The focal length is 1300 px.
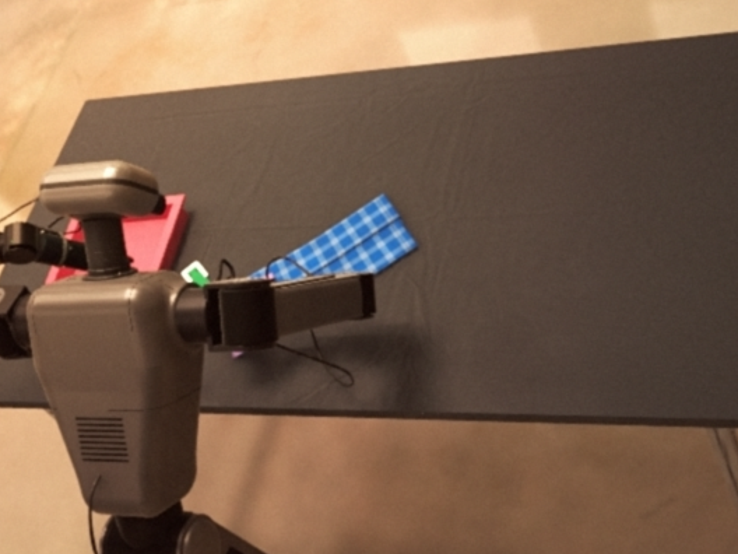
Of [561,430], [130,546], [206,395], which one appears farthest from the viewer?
[561,430]

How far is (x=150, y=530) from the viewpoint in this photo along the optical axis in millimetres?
2161

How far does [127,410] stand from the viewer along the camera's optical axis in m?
2.069

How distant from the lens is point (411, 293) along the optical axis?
252.6 cm

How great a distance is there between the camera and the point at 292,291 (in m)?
2.093

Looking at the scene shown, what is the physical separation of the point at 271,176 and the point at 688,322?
1034 millimetres

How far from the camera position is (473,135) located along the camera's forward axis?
2.717 m

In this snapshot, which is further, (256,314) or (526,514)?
(526,514)

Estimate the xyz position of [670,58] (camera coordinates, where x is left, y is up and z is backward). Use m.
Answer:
(-0.605, 0.440, -2.632)

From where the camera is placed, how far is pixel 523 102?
2716mm

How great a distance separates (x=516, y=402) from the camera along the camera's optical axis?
228.7cm

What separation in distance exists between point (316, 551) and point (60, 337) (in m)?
1.470

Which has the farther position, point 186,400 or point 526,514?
point 526,514

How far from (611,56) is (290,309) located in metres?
1.014

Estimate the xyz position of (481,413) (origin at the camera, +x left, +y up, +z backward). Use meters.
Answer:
(-0.198, -0.240, -2.302)

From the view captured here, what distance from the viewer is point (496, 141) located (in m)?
2.678

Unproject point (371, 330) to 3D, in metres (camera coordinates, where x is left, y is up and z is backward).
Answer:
(-0.004, -0.104, -2.509)

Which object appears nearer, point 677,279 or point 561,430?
point 677,279

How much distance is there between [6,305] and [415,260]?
80.4 cm

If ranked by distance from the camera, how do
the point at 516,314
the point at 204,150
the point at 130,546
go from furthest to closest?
the point at 204,150
the point at 516,314
the point at 130,546

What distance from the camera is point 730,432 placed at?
7.762ft

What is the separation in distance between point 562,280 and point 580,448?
3.184 feet

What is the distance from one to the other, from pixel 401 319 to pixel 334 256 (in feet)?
0.776
